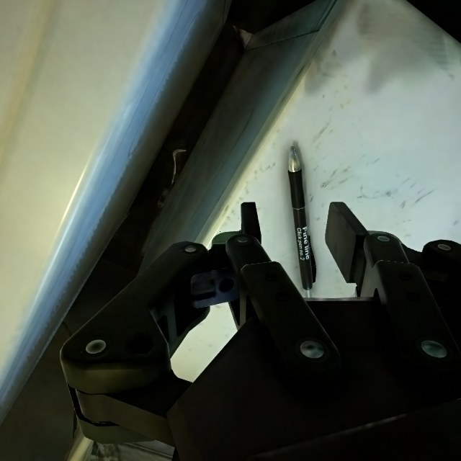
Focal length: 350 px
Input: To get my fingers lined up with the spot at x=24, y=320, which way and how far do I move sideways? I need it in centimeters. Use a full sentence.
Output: The horizontal offset in the image from the tool tip to the spot at x=24, y=320 is 17.5 cm left.
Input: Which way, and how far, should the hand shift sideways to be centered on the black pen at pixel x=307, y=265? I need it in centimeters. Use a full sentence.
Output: The lateral move that lines the hand up with the black pen at pixel x=307, y=265 is 4.2 cm right.
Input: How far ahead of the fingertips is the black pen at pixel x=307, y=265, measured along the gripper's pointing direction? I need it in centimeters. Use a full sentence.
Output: The remaining forward travel before the fingers are even with the black pen at pixel x=307, y=265 is 11.7 cm.
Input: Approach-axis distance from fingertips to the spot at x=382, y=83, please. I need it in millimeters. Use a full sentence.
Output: The approach depth from the fingertips to the spot at x=382, y=83 is about 130 mm.
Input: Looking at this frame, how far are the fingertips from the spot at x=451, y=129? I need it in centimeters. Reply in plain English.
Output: Straight-line range from the fingertips to the spot at x=451, y=129: 19.9 cm.
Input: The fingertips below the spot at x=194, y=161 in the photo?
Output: Yes.
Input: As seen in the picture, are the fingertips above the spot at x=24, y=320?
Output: Yes.
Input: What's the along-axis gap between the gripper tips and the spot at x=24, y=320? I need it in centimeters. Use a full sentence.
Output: Along the tool axis, the spot at x=24, y=320 sits beyond the tool tip by 4.1 cm.
